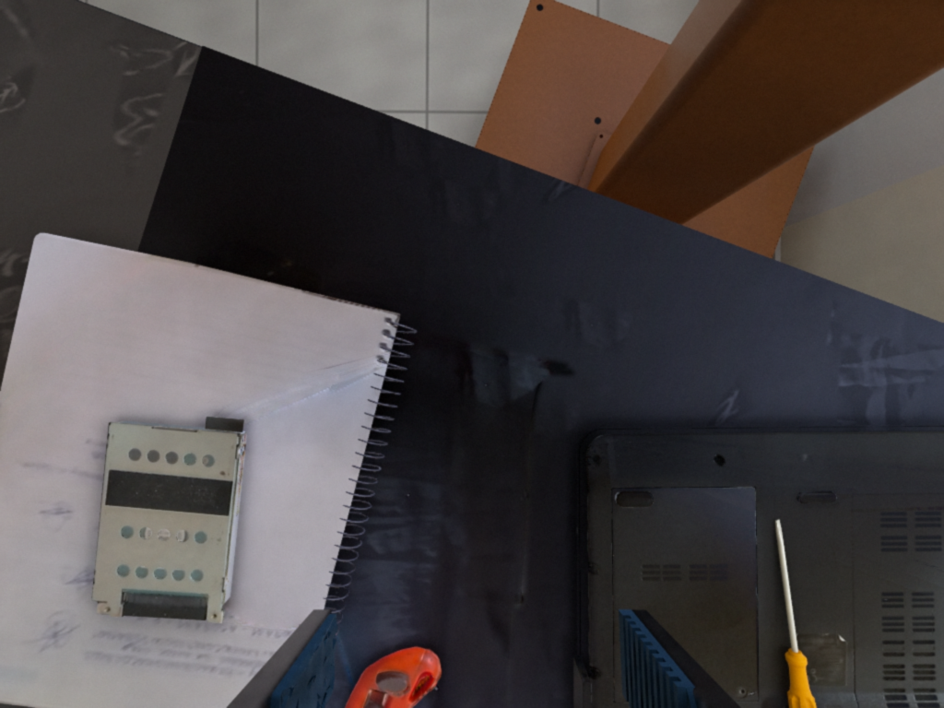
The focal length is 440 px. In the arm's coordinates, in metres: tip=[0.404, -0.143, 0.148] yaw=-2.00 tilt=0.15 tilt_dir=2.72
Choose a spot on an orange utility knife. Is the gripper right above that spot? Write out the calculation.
Orange utility knife: at (418, 666)
Where the gripper would land: (475, 487)
Gap right in the image: about -0.036 m
Gap up in the image: about -0.110 m
Image right, in the arm's axes = (cos(yaw), sin(yaw)) = (cos(-2.00), sin(-2.00)) = (-0.416, -0.909)
Image up, in the arm's axes = (-sin(yaw), cos(yaw)) = (0.909, -0.416)
Move = gap right * image right + gap up * image up = -0.036 * (-0.416, -0.909) + (-0.110) * (0.909, -0.416) = (-0.085, 0.078) m
New position = tip + move = (0.404, -0.143) + (-0.085, 0.078) = (0.319, -0.065) m
Length of the move = sqrt((-0.085)^2 + 0.078^2) = 0.115 m
Lined up (within 0.02 m)? 0.115 >= 0.02, so no
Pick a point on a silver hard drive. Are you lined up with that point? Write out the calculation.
Silver hard drive: at (167, 534)
Where the gripper would land: (475, 487)
Gap right in the image: about -0.180 m
Gap up in the image: about -0.013 m
Image right, in the arm's axes = (cos(yaw), sin(yaw)) = (cos(-2.00), sin(-2.00)) = (-0.416, -0.909)
Image up, in the arm's axes = (-sin(yaw), cos(yaw)) = (0.909, -0.416)
Move = gap right * image right + gap up * image up = -0.180 * (-0.416, -0.909) + (-0.013) * (0.909, -0.416) = (0.063, 0.169) m
New position = tip + move = (0.404, -0.143) + (0.063, 0.169) = (0.467, 0.026) m
Length of the move = sqrt(0.063^2 + 0.169^2) = 0.180 m
Lined up (within 0.02 m)? 0.180 >= 0.02, so no
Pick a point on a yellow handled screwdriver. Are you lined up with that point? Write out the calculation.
Yellow handled screwdriver: at (798, 693)
Where the gripper would land: (475, 487)
Gap right in the image: about 0.183 m
Gap up in the image: about -0.103 m
Image right, in the arm's axes = (cos(yaw), sin(yaw)) = (cos(-2.00), sin(-2.00)) = (-0.416, -0.909)
Image up, in the arm's axes = (-sin(yaw), cos(yaw)) = (0.909, -0.416)
Move = gap right * image right + gap up * image up = 0.183 * (-0.416, -0.909) + (-0.103) * (0.909, -0.416) = (-0.170, -0.123) m
New position = tip + move = (0.404, -0.143) + (-0.170, -0.123) = (0.234, -0.266) m
Length of the move = sqrt((-0.170)^2 + (-0.123)^2) = 0.210 m
Lined up (within 0.02 m)? 0.210 >= 0.02, so no
